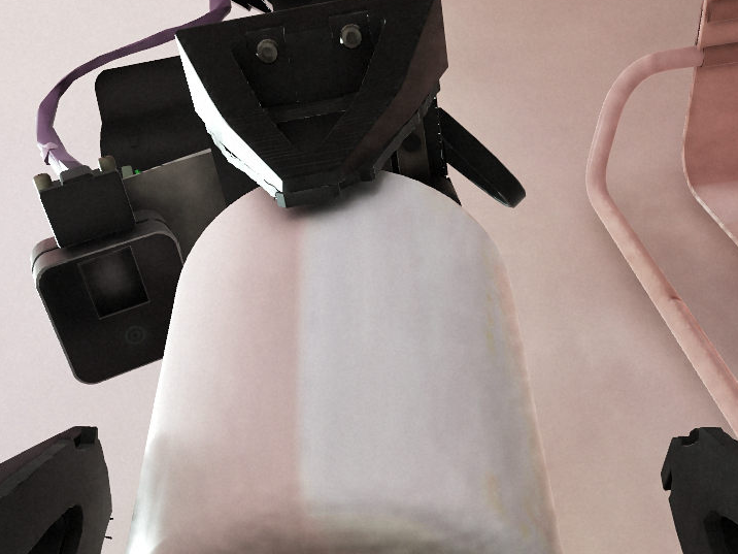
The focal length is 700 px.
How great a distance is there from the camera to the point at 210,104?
157 millimetres

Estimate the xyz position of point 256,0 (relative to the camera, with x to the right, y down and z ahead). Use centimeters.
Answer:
(-5.1, -12.5, 31.4)

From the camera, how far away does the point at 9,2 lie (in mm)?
1481

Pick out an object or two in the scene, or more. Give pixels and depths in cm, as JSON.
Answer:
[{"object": "pink trolley cart", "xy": [713, 153], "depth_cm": 71.6}]

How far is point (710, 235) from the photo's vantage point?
0.700 m

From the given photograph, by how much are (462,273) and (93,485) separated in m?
0.067

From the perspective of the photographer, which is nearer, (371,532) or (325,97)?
(371,532)

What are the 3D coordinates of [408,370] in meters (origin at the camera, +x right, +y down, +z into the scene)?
(0.005, 0.012, 0.092)

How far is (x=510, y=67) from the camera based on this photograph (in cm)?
100.5

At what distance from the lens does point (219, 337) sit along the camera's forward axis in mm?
105

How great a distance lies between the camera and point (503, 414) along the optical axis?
9.6 centimetres

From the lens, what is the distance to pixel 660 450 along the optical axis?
0.534m

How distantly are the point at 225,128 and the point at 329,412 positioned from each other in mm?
87

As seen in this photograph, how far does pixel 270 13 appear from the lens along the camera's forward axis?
176 millimetres

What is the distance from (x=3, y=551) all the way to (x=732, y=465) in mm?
90

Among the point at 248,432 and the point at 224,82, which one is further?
the point at 224,82

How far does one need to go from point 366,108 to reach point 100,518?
0.089m

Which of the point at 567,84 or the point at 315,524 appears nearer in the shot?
the point at 315,524
